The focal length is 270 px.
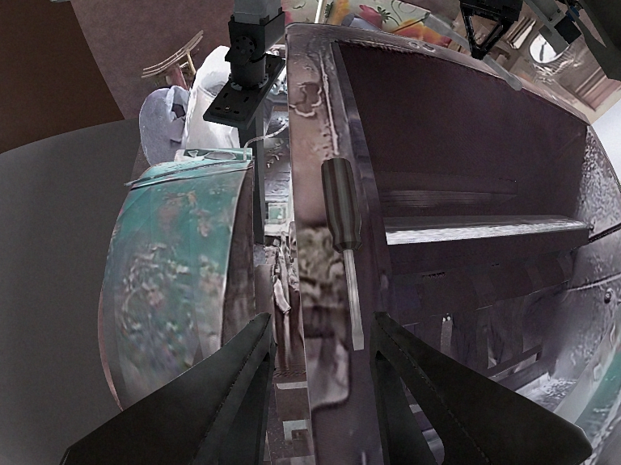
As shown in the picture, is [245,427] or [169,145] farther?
[169,145]

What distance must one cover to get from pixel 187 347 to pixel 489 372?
0.596m

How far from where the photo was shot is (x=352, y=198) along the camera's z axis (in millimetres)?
156

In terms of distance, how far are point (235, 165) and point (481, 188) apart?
57.1cm

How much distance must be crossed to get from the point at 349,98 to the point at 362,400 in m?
0.229

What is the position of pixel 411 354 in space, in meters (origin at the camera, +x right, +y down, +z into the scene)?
(0.024, 0.029, 0.055)

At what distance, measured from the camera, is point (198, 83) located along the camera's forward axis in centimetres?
91.5

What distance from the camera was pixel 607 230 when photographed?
0.312 m

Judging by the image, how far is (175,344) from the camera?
0.658ft

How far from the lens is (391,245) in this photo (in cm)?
28.6

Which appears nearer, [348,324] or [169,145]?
[348,324]

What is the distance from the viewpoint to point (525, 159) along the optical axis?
47.9 cm

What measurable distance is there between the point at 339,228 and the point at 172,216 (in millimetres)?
184

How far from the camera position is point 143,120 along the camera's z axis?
3.449 ft

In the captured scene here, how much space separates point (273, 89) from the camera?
3.101 ft

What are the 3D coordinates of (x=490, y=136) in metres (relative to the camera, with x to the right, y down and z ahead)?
(0.343, -0.184, 0.408)

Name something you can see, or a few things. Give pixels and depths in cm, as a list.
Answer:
- screwdriver (348, 224): 15.0 cm
- long grey bar (433, 22): 22.4 cm

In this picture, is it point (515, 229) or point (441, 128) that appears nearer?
point (515, 229)
